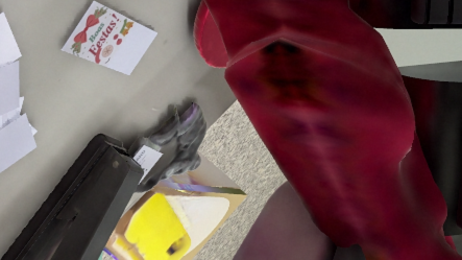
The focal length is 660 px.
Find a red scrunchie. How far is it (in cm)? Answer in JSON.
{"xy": [385, 195], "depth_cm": 7.7}
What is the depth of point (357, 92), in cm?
7.7
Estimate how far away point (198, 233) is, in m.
0.759
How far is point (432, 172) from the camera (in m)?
0.093
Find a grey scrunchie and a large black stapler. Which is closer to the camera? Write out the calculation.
Grey scrunchie: at (178, 141), depth ≈ 54.1 cm
Large black stapler: at (64, 233), depth ≈ 45.9 cm
Comparison: 45.9 < 54.1
Closer: large black stapler
